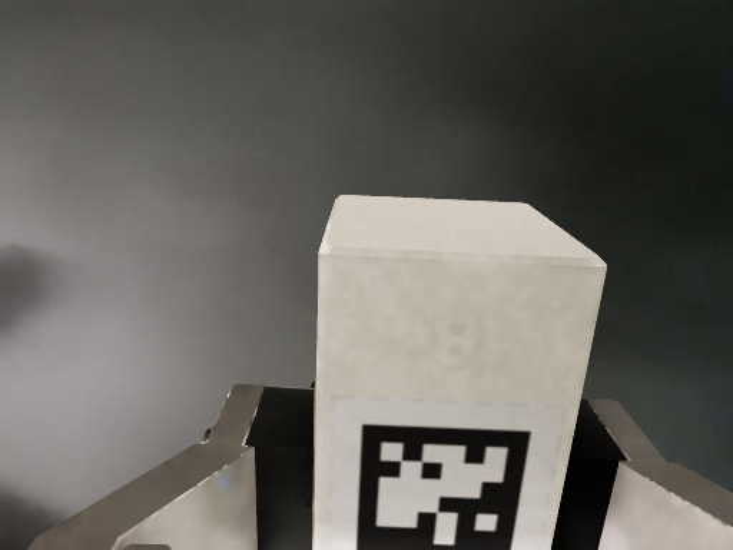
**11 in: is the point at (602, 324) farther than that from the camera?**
No

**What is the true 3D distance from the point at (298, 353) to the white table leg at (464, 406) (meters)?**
About 0.098 m apart.

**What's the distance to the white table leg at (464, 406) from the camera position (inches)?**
Maybe 2.4 in.

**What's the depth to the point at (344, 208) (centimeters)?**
I'd estimate 7.3 cm.

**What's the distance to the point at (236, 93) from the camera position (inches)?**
Roughly 5.1 in from the viewpoint.

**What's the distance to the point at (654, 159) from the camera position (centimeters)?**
Estimated at 13.3 cm.

